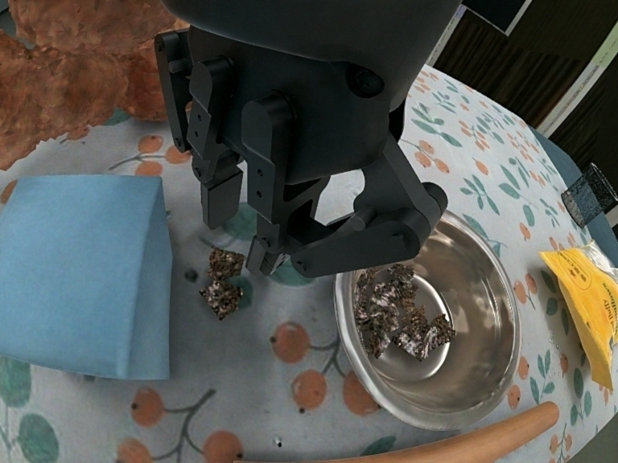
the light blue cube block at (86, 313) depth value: 6.5 centimeters
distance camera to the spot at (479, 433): 12.2 centimeters
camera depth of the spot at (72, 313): 6.3 centimeters
